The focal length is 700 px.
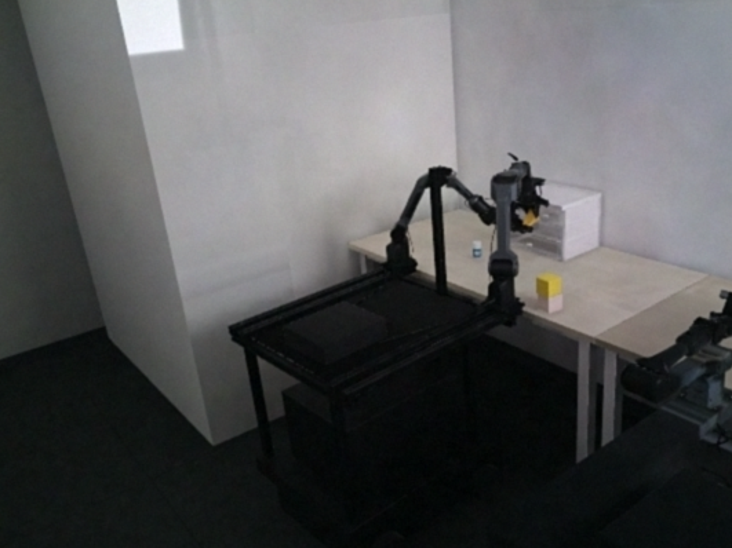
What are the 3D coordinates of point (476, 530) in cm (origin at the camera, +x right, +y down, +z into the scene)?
(39.8, 92.8, 249.4)

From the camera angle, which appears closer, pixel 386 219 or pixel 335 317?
pixel 335 317

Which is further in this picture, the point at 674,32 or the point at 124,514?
the point at 124,514

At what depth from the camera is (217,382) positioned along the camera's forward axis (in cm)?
310.7

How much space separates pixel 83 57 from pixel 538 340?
2420 mm

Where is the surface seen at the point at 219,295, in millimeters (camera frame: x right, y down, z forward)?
(-616, 91, 3006)

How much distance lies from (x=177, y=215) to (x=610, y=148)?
174.1 cm

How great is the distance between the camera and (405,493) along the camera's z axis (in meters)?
2.350

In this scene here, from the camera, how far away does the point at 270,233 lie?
120.65 inches

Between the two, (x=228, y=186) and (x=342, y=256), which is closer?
(x=228, y=186)

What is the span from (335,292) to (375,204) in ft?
2.402

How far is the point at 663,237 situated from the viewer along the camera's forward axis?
8.748ft

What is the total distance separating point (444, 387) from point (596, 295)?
2.104 feet

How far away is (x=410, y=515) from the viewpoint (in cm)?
241.1

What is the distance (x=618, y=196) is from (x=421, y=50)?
45.31 inches

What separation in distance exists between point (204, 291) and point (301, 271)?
17.86 inches

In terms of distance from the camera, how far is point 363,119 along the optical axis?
3175 millimetres

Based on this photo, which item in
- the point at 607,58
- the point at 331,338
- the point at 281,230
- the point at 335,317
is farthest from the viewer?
the point at 281,230

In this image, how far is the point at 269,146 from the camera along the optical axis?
9.696 ft

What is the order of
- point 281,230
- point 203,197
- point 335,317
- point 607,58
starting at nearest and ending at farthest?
point 335,317 < point 607,58 < point 203,197 < point 281,230

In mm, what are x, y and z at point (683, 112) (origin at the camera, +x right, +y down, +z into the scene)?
(1138, -582, 2456)

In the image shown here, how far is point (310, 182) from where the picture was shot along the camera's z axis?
3.109 m

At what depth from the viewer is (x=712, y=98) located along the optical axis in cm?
235.4
